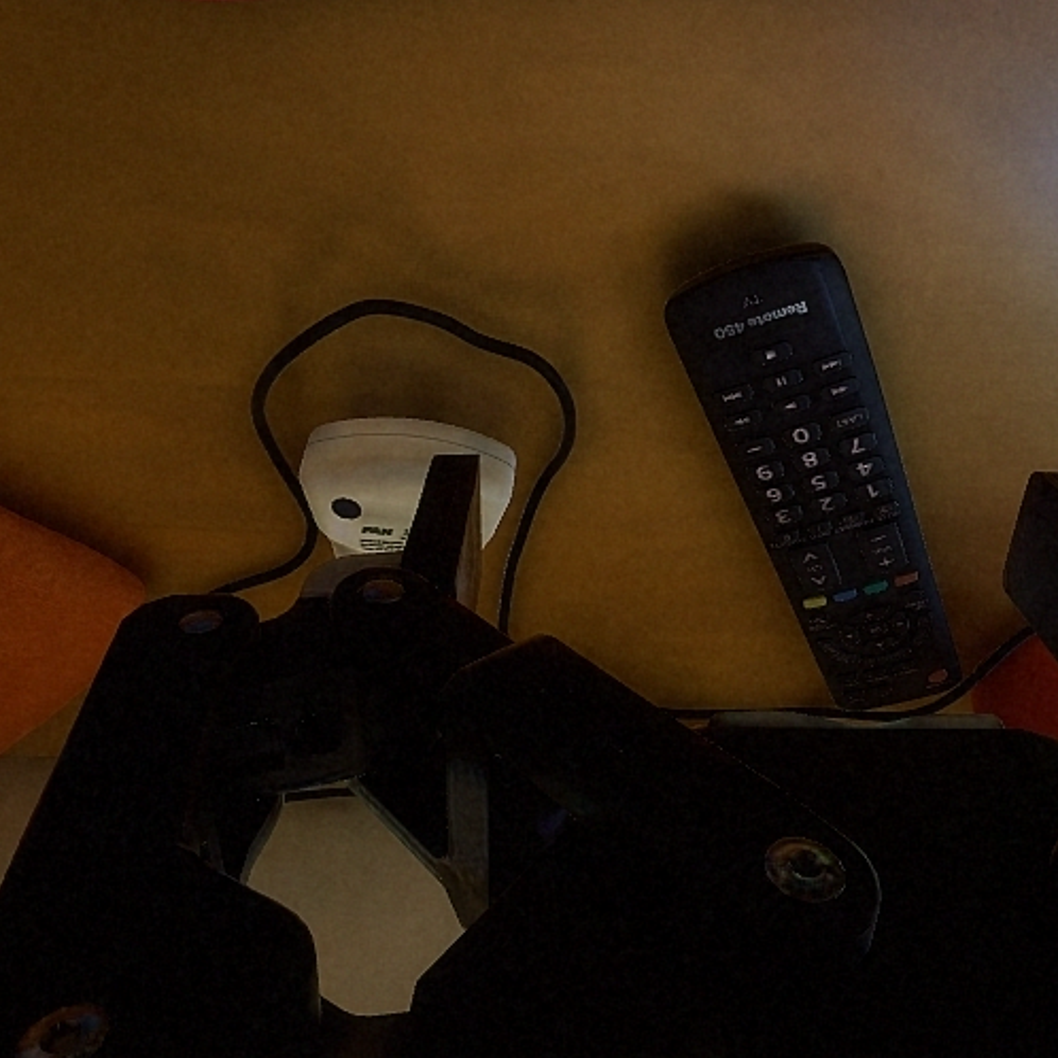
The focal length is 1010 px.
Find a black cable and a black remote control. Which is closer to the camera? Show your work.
Black cable: at (256, 398), depth ≈ 28.3 cm
Black remote control: at (810, 472), depth ≈ 31.9 cm
Compare the depths: 28.3 < 31.9
Answer: black cable
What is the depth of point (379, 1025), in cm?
7.6
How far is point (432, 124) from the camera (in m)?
0.261
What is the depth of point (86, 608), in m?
0.358
